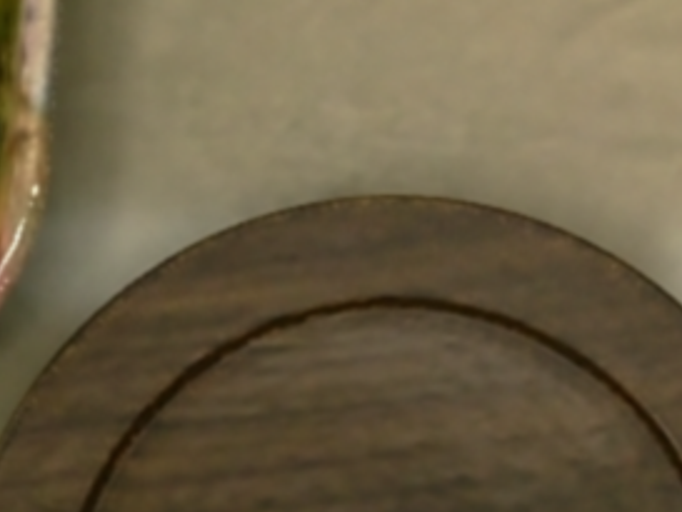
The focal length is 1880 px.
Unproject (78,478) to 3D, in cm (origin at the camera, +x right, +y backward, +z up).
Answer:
(-2.7, -19.8, -2.3)

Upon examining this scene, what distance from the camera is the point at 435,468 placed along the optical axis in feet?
0.641

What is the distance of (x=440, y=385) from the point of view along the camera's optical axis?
197 millimetres

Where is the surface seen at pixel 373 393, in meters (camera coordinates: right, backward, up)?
(0.003, -0.197, -0.014)

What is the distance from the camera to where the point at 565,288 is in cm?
19.5

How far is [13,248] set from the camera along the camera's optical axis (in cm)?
19.1

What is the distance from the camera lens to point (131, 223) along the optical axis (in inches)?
8.23

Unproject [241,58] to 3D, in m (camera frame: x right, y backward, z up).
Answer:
(-0.011, -0.210, 0.022)

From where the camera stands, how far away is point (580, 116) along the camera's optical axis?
0.673 feet

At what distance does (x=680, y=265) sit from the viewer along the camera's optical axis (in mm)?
202

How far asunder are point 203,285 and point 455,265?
0.027m

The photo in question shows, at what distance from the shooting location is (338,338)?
19.8 cm

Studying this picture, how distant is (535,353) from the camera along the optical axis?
0.196 metres
